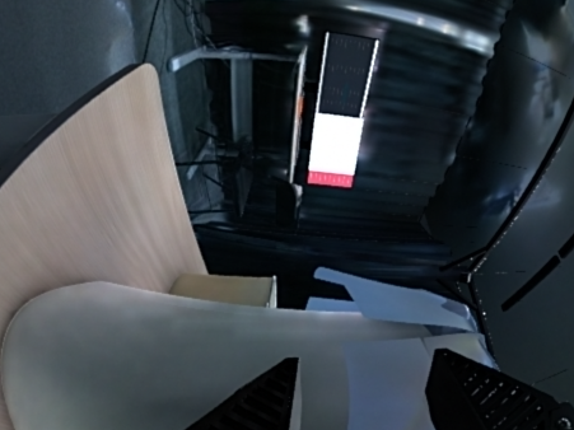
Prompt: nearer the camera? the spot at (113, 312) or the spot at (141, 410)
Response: the spot at (141, 410)

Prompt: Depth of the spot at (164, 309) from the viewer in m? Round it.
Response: about 0.14 m

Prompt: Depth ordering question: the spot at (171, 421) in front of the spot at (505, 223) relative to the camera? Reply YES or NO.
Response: YES

